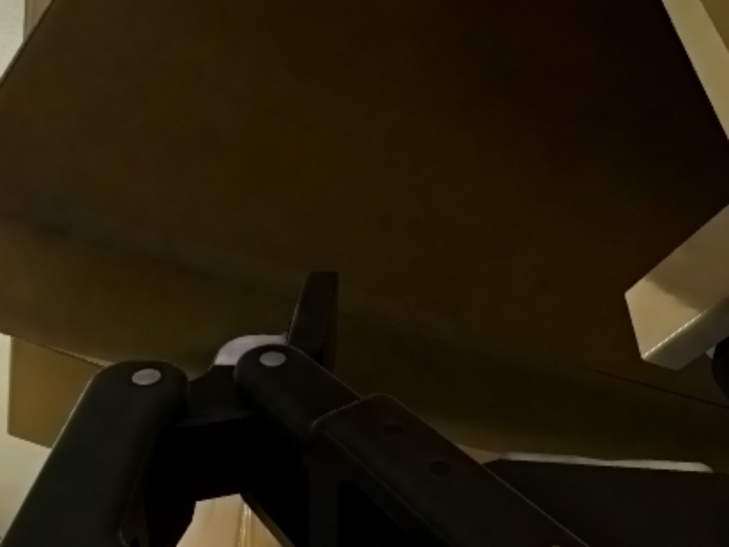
Taking depth into account, the spot at (599, 106) and the spot at (412, 129) are 0.16 m apart.
The spot at (572, 244) appears at a camera distance of 0.35 m.
From the viewpoint of this photo, the spot at (343, 216) is 0.30 m away.
Comparing the spot at (602, 182) with the spot at (705, 404), the nearer to the camera is the spot at (705, 404).
Comparing how far the spot at (599, 106) and the spot at (412, 129) are from the camera, the farther is the spot at (599, 106).
From the lens, the spot at (648, 4) is about 0.57 m away.
